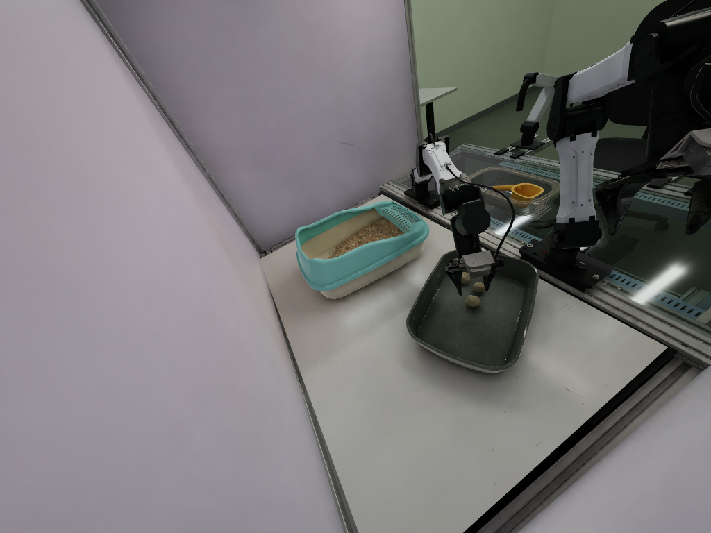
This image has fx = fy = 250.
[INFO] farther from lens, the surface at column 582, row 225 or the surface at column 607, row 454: The surface at column 582, row 225.
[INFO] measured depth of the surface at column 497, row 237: 872 millimeters.
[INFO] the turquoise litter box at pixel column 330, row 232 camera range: 1047 millimeters.
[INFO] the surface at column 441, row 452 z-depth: 493 millimeters.
